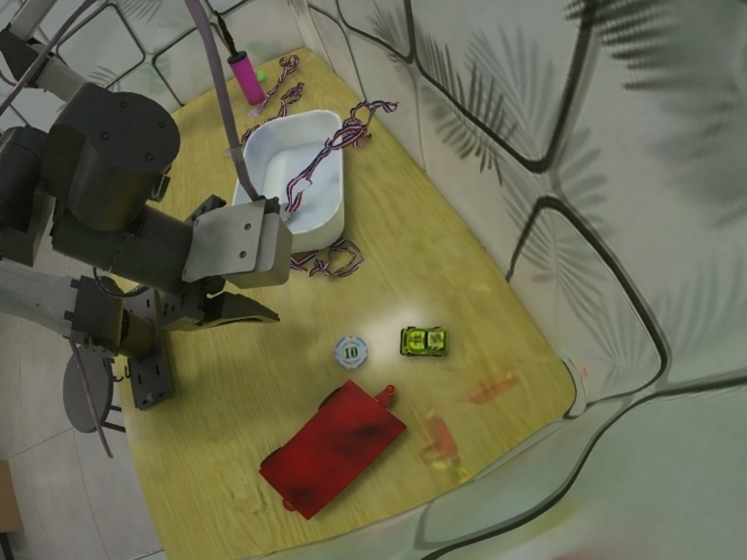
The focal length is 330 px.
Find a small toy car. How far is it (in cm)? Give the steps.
Location: (409, 347)
Edges: (400, 341), (449, 341)
Apparent size = 449 − 400 = 49 px
Real size ≈ 5.6 cm
Distance = focal length × real size ÷ apparent size = 330 × 5.6 ÷ 49 = 37.7 cm
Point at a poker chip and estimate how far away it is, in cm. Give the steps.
Location: (353, 349)
Edges: (334, 352), (367, 352)
Apparent size = 367 − 334 = 33 px
Real size ≈ 4.0 cm
Distance = focal length × real size ÷ apparent size = 330 × 4.0 ÷ 33 = 40.0 cm
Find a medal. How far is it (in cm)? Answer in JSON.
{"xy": [327, 144], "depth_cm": 43.8}
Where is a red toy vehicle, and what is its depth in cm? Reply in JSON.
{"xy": [326, 448], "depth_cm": 30.9}
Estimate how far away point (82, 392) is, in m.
0.701
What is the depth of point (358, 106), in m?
0.422
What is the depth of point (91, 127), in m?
0.100
